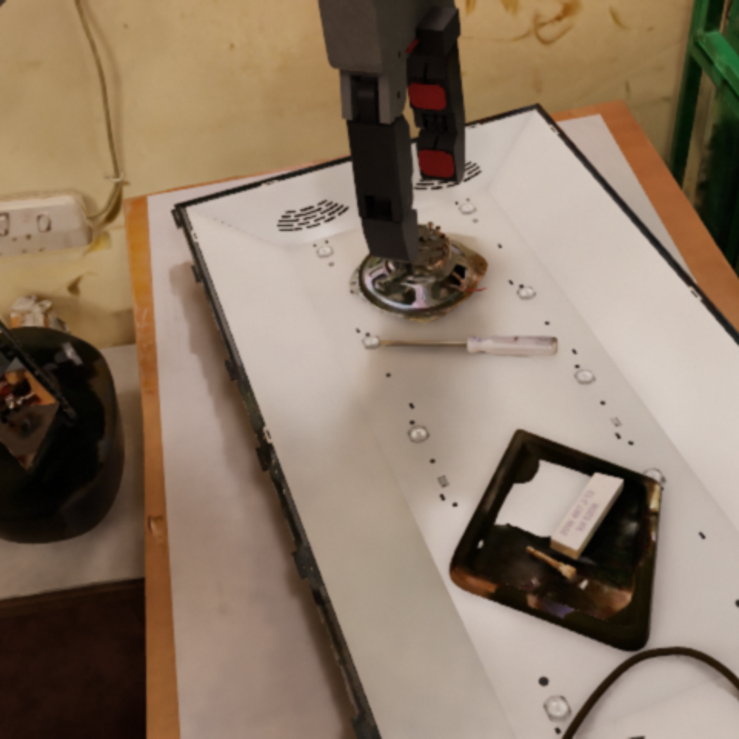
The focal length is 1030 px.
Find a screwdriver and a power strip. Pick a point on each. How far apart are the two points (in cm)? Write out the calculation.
Screwdriver: pixel (522, 344), depth ~ 91.6 cm
Power strip: pixel (33, 211), depth ~ 129.1 cm
Offset in the image plane ~ 60.6 cm
Depth offset = 129.1 - 91.6 = 37.5 cm
Straight-line distance = sqrt(offset in the image plane**2 + depth offset**2) = sqrt(60.6**2 + 37.5**2) = 71.3 cm
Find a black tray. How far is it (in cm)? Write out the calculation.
Pixel: (488, 571)
Opposite edges: (479, 504), (655, 571)
Span in the image = sqrt((655 - 479)**2 + (571 - 504)**2) = 188 px
True span ~ 14.3 cm
Depth = focal length * true span / span in the image = 1030 * 14.3 / 188 = 78.3 cm
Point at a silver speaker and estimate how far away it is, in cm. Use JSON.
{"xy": [391, 291], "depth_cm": 98.8}
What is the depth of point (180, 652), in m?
0.80
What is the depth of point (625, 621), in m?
0.74
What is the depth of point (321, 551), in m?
0.76
